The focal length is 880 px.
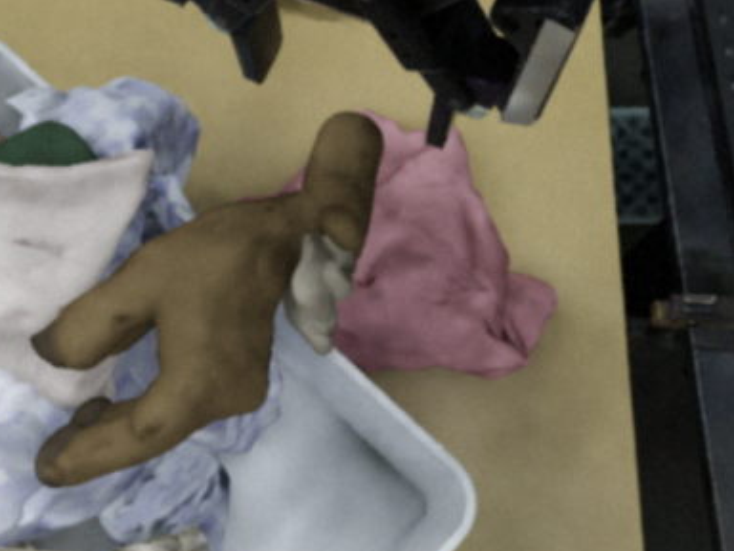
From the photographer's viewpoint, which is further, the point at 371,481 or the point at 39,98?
the point at 371,481

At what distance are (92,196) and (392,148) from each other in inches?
10.10

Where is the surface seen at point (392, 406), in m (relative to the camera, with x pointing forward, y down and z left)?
(0.426, 0.063, -0.012)

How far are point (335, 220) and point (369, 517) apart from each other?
25.2 cm

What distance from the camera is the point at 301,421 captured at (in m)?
0.58

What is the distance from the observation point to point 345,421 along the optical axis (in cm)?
58.1

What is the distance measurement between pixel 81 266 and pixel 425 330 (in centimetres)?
21.3

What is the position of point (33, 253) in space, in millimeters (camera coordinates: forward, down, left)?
(411, -11, 160)

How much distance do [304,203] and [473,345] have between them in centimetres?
17.2

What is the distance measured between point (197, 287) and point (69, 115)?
0.15 meters

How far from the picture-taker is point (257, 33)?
31.0 cm

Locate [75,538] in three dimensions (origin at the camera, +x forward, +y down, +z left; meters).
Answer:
(0.559, 0.173, 0.191)

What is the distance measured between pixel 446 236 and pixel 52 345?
0.24m

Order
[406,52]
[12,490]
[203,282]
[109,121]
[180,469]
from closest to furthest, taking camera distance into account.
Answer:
[406,52], [203,282], [12,490], [109,121], [180,469]

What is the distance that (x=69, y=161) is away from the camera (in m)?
0.43

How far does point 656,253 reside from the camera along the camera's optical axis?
2.978 feet

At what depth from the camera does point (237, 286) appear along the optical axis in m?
0.39

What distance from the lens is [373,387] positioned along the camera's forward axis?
42.8cm

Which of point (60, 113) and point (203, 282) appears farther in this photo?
point (60, 113)

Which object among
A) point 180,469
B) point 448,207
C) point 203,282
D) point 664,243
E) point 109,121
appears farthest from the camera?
point 664,243

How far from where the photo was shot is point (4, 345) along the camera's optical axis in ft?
1.38

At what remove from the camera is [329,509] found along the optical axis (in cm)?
56.5
